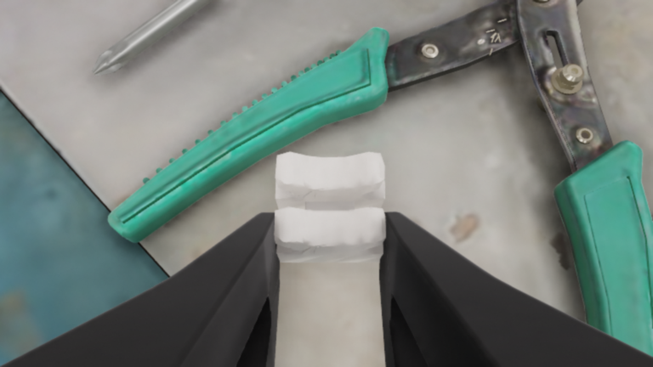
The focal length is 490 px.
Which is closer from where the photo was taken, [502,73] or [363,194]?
[363,194]

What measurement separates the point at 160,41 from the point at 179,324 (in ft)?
0.397

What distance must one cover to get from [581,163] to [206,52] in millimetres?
103

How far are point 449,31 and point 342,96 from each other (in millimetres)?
36

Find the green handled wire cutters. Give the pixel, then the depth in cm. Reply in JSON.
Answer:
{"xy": [618, 257], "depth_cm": 10.9}

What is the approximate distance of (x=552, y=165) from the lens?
128mm

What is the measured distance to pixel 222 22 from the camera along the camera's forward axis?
0.145m

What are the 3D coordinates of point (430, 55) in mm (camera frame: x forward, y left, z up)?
(130, -27, 34)

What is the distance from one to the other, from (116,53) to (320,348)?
91mm

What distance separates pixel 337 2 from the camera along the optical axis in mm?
147

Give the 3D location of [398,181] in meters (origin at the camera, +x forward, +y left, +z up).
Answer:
(0.127, -0.018, 0.001)

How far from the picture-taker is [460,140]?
0.131 m

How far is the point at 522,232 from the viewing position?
0.400ft

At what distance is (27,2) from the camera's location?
5.82 inches

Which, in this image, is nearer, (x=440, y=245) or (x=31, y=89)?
(x=440, y=245)

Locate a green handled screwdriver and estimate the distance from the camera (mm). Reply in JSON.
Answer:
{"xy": [163, 19], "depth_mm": 133}

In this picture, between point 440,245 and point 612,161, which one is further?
point 612,161

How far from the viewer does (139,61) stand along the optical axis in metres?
0.140

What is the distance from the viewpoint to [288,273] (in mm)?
119
